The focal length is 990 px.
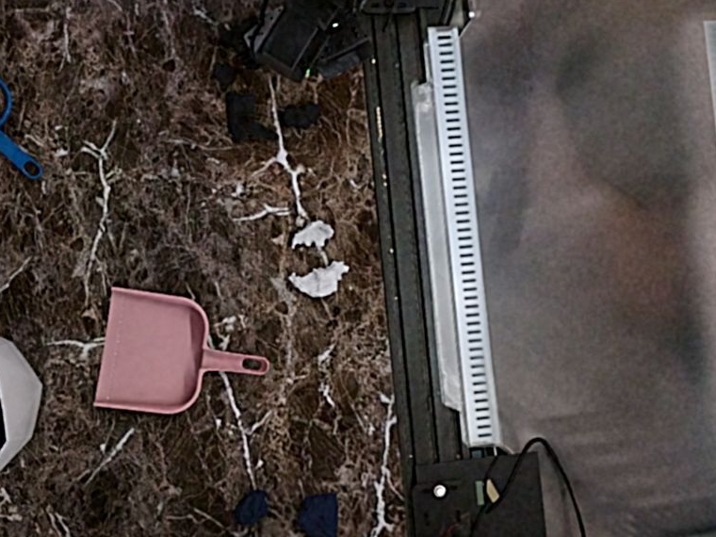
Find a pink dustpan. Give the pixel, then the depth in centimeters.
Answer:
(141, 335), 121.4 centimeters

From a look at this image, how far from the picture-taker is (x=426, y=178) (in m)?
1.262

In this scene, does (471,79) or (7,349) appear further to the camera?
(471,79)

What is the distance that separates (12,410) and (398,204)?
53.2 cm

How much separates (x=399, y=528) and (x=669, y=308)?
0.453 m

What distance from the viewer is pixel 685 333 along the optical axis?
4.200 ft

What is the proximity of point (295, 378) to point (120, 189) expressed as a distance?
0.317m

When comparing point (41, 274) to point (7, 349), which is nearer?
point (7, 349)

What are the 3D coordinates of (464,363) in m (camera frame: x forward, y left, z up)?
(1.248, -0.136, -0.120)

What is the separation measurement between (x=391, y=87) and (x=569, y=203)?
0.905ft

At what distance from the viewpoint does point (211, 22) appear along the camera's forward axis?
1253 mm

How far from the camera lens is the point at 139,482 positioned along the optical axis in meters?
1.203

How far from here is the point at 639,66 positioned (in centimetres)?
130.1

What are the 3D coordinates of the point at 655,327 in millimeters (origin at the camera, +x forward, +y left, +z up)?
(1277, -390, -77)

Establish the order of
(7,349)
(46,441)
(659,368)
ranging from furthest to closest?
(659,368) > (46,441) > (7,349)

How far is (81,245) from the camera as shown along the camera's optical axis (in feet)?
3.994

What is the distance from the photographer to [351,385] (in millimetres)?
1236

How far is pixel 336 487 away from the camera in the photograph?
122.5 centimetres

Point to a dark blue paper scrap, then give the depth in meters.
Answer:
(245, 509), 1.190 meters

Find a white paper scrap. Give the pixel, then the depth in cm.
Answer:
(316, 279), 122.6 cm
